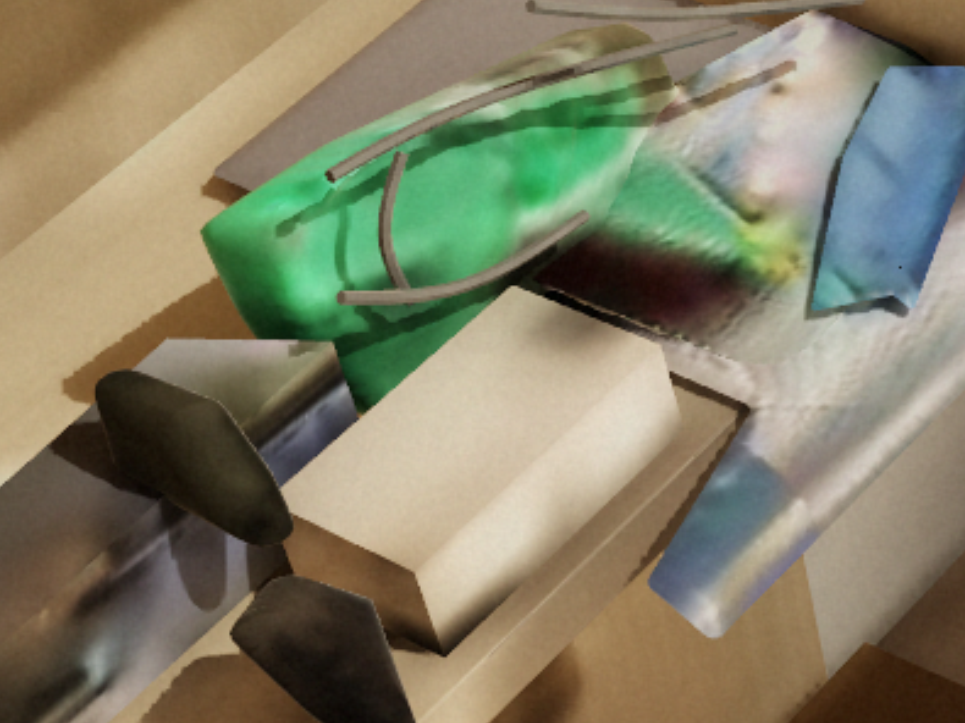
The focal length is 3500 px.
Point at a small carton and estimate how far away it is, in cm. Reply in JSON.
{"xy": [448, 482], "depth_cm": 85.3}
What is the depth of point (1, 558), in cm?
83.9
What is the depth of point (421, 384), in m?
0.883
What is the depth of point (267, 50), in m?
1.069
